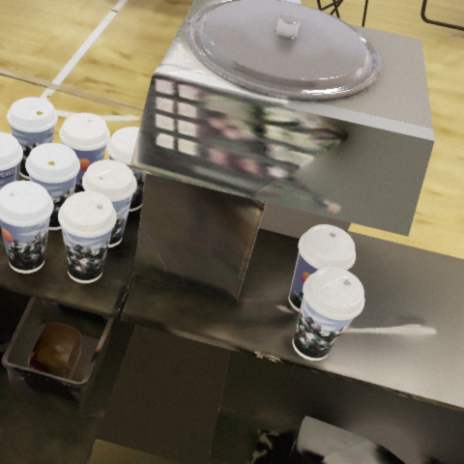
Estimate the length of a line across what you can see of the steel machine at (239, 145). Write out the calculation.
Actual span: about 35.8 cm
Opposite edges: (141, 119), (420, 193)
Span in the image = sqrt((420 - 141)^2 + (193 - 119)^2) = 289 px
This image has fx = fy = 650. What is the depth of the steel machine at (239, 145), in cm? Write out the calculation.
Depth = focal length * actual span / span in the image = 650 * 35.8 / 289 = 80.5 cm
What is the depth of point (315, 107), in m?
0.810
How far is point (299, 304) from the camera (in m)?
1.089
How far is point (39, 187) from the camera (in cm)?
103.3
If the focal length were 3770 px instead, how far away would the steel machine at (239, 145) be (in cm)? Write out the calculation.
Depth = focal length * actual span / span in the image = 3770 * 35.8 / 289 = 467.0 cm
